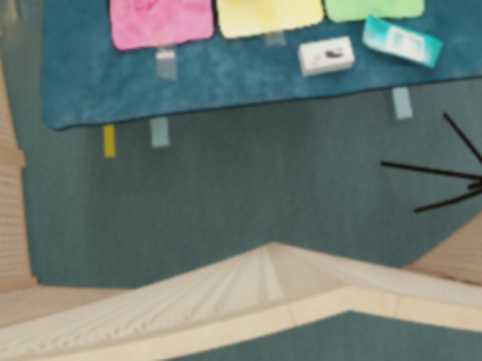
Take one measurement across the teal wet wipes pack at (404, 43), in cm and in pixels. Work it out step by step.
Physical span ≈ 20.9 cm
Endpoints: (365, 29), (438, 55)
Apparent span = sqrt((438 - 365)^2 + (55 - 29)^2) = 77 px
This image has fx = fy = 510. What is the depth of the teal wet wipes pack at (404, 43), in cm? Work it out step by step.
Distance from the camera = focal length * physical span / apparent span = 510 * 20.9 / 77 = 138.4 cm
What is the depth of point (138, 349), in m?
0.273
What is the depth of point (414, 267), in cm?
179.8
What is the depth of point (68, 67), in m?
1.301
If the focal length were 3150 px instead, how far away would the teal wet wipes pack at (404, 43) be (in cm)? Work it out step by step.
Distance from the camera = focal length * physical span / apparent span = 3150 * 20.9 / 77 = 855.0 cm
